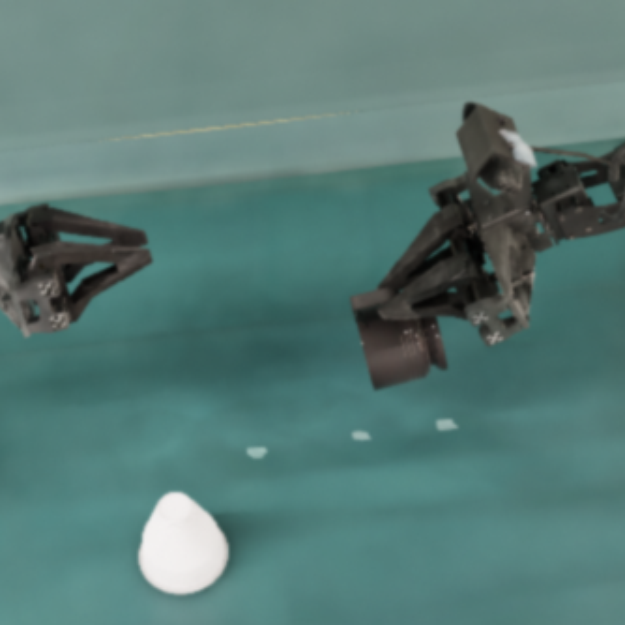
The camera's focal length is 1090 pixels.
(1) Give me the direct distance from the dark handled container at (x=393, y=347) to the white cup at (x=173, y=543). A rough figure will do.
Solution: approximately 10 inches
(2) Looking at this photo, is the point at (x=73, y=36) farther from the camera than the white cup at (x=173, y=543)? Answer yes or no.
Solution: yes
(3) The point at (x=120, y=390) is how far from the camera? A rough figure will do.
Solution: approximately 43 inches
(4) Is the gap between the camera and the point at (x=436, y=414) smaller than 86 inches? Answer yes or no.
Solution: yes
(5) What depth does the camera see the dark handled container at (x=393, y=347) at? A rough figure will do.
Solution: approximately 36 inches
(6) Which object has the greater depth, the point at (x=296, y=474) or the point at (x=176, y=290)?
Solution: the point at (x=176, y=290)
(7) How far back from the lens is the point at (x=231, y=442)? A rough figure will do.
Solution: approximately 41 inches
